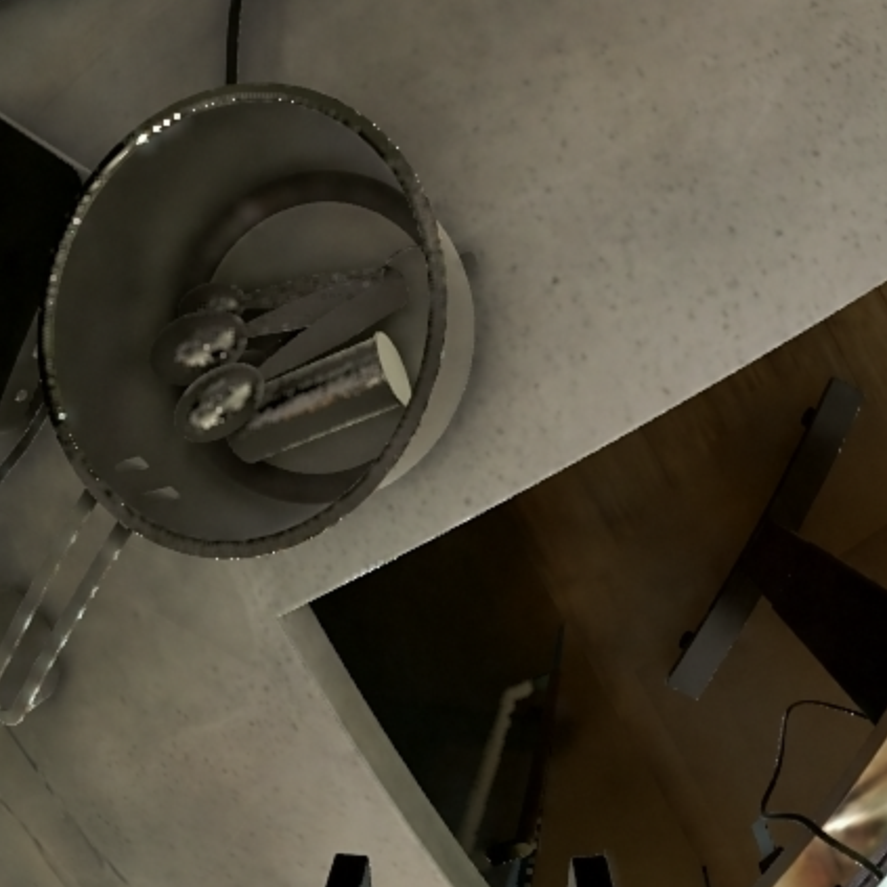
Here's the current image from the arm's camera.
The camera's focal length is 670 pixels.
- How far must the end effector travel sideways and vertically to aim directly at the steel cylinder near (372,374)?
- Left 4.2 cm, up 10.9 cm
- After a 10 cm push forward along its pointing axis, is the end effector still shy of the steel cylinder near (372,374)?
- Yes
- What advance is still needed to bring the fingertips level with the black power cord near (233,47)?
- 19.5 cm
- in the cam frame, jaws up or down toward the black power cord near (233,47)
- Up
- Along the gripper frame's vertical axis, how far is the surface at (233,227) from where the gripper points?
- Up 18.5 cm
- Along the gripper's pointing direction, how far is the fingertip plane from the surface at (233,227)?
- 20.9 cm
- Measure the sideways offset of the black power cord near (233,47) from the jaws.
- Left 12.6 cm
